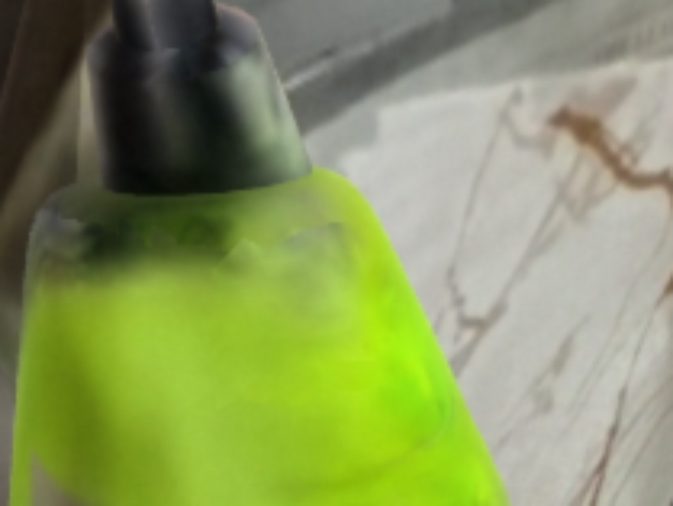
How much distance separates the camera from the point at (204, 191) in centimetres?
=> 6.9 cm
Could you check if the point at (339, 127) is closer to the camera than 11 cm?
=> no
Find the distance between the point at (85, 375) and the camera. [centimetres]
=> 6.5 cm
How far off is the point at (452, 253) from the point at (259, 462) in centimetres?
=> 21.4 cm
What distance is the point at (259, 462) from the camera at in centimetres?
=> 6.3 cm
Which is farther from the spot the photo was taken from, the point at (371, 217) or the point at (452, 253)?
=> the point at (452, 253)
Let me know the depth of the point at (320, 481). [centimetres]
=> 6.4 cm
